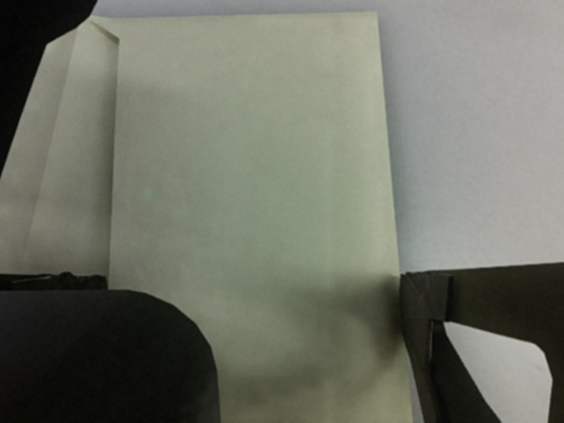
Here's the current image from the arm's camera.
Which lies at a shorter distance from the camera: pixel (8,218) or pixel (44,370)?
pixel (44,370)
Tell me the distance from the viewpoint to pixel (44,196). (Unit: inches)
4.8 inches
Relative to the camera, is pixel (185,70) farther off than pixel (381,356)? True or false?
true
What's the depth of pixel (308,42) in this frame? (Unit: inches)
5.2 inches
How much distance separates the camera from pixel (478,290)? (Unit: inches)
2.3 inches
